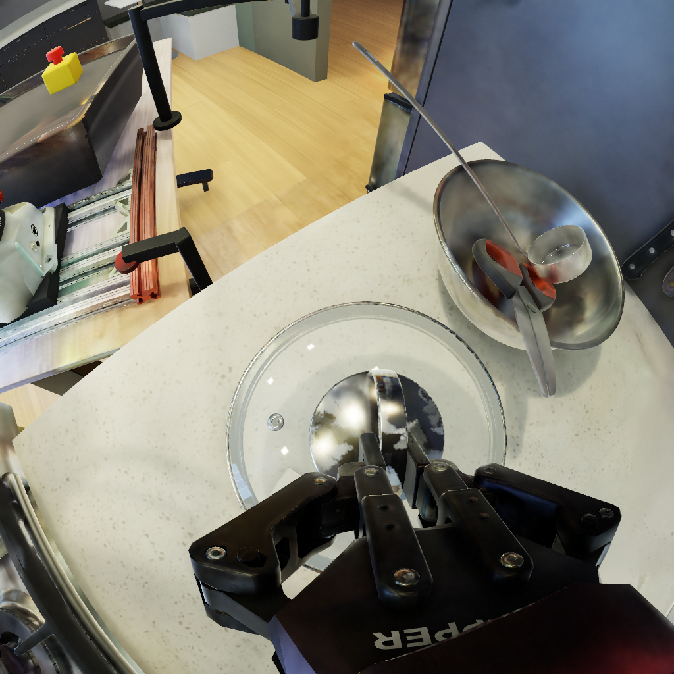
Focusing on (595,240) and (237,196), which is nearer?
(595,240)

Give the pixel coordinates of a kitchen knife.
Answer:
(632,267)

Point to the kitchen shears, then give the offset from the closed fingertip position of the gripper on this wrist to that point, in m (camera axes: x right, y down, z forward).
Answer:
[528,312], offset (0.115, -0.074, 0.061)

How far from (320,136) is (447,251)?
181.8 centimetres

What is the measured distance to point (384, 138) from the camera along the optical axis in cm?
58.8

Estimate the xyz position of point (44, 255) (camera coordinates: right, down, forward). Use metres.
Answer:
(-0.464, -0.130, 0.402)

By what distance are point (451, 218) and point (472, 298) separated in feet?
0.38

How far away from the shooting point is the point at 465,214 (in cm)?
31.9

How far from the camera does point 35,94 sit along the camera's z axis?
1.412ft

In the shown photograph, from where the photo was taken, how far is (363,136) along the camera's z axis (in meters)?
1.73

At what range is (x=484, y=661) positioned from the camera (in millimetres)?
25

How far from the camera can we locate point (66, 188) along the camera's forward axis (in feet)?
1.52

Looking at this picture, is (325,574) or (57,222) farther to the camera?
(57,222)

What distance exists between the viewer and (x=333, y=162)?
1620 millimetres

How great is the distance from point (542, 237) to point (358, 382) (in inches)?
10.37

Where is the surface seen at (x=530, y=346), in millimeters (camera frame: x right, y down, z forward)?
(119, 6, 190)

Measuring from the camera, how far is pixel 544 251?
311 millimetres

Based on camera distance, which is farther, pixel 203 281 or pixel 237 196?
pixel 237 196

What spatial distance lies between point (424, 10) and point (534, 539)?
0.59 metres

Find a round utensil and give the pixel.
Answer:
(562, 251)
